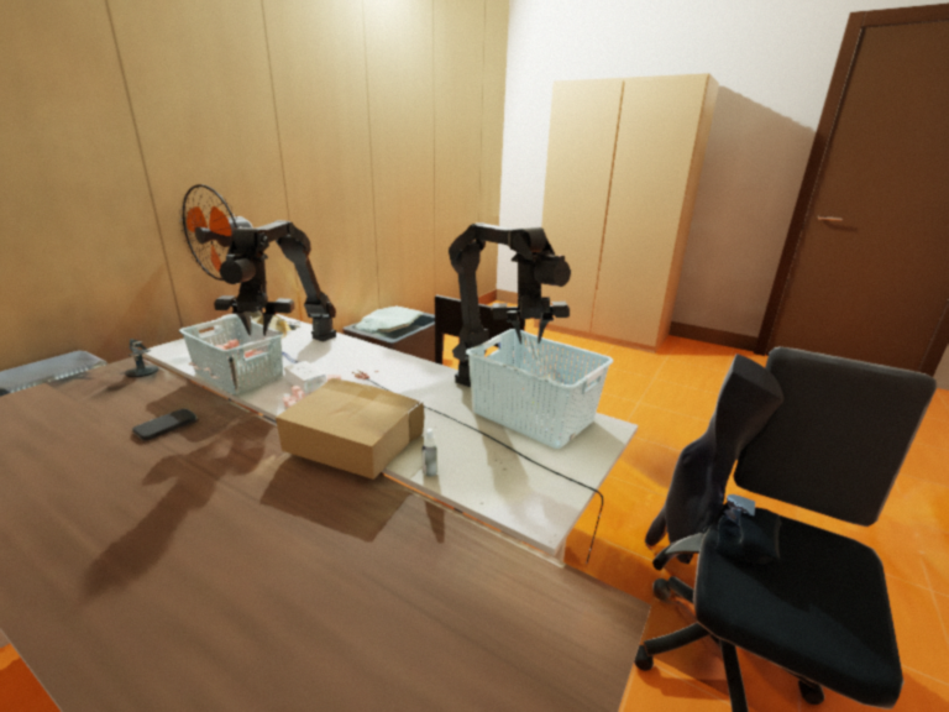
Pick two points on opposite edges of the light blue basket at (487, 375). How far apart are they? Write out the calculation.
Real size ~ 33.4 cm
Opposite edges: (469, 368), (597, 407)
Size in the image = sqrt((597 - 469)**2 + (407 - 368)**2) = 134 px
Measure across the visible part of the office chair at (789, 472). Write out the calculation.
Real size ~ 75.7 cm
Opposite edges: (769, 661), (803, 349)
Size in the image = sqrt((803 - 769)**2 + (661 - 349)**2) = 314 px
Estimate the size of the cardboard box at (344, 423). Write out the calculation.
Real size ~ 27.9 cm
Opposite edges: (290, 406), (408, 443)
Size in the image = sqrt((408 - 290)**2 + (443 - 406)**2) = 124 px
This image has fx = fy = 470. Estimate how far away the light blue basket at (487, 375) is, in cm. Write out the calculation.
Depth = focal length * real size / size in the image = 470 * 33.4 / 134 = 117.1 cm
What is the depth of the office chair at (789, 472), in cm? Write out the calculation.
Depth = focal length * real size / size in the image = 470 * 75.7 / 314 = 113.3 cm
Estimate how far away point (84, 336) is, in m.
1.834
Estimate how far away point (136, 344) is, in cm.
141.1
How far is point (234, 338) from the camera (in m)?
1.505
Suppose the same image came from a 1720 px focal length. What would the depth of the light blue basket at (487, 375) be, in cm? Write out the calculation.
Depth = focal length * real size / size in the image = 1720 * 33.4 / 134 = 428.7 cm
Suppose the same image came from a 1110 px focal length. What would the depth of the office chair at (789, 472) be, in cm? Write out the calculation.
Depth = focal length * real size / size in the image = 1110 * 75.7 / 314 = 267.6 cm
